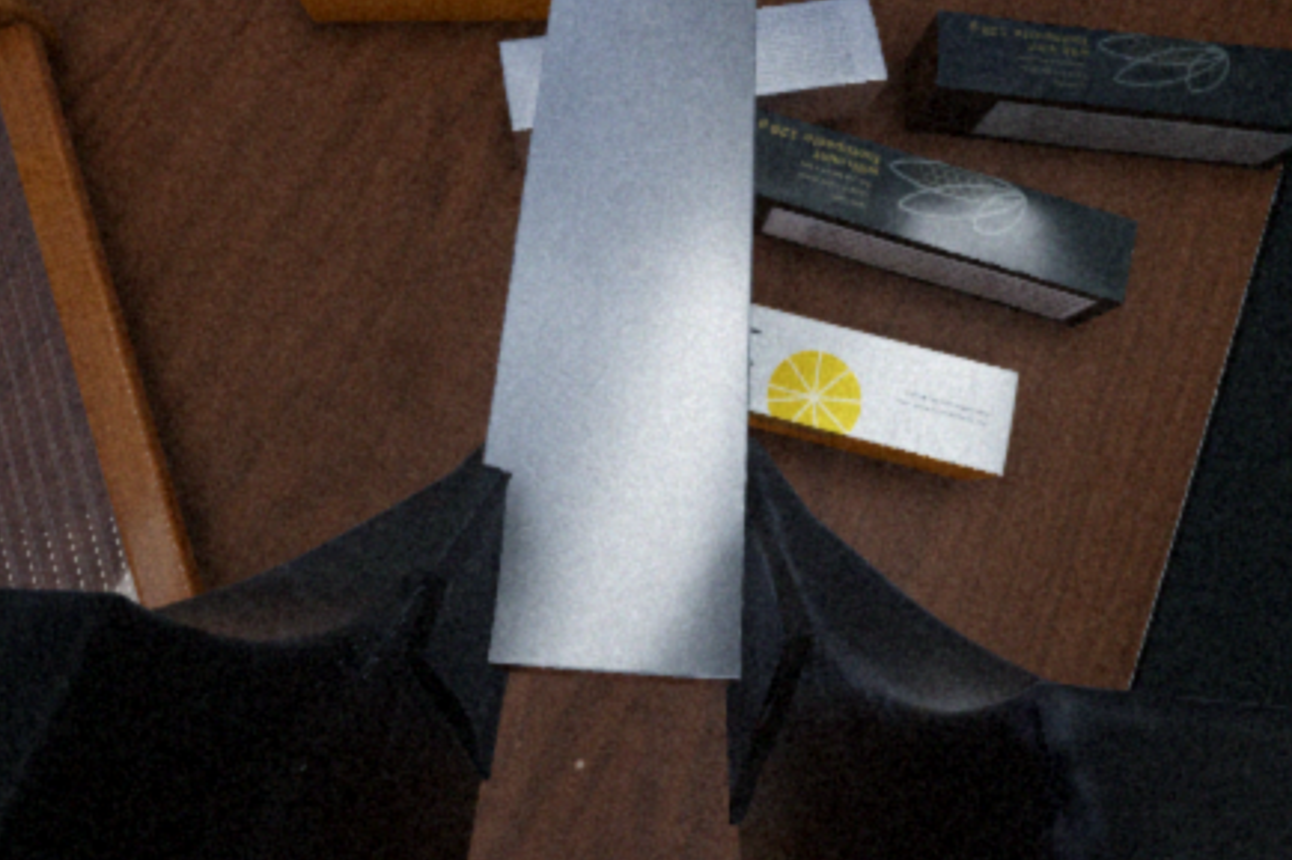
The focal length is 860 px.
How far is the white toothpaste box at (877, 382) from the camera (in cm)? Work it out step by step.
Real size ≈ 5.0 cm
Endpoints: (860, 454), (889, 339)
Size in the image = sqrt((889 - 860)^2 + (454 - 339)^2) = 119 px
Distance from the camera = focal length * real size / size in the image = 860 * 5.0 / 119 = 36.1 cm
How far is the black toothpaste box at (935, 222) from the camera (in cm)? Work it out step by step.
Real size ≈ 5.4 cm
Endpoints: (918, 282), (951, 167)
Size in the image = sqrt((951 - 918)^2 + (282 - 167)^2) = 120 px
Distance from the camera = focal length * real size / size in the image = 860 * 5.4 / 120 = 38.7 cm
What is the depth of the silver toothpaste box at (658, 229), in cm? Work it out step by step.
Real size ≈ 3.6 cm
Endpoints: (518, 227), (752, 232)
Size in the image = sqrt((752 - 518)^2 + (232 - 227)^2) = 234 px
Distance from the camera = focal length * real size / size in the image = 860 * 3.6 / 234 = 13.2 cm
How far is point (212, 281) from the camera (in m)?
0.380
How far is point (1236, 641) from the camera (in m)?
0.365
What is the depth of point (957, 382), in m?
0.349
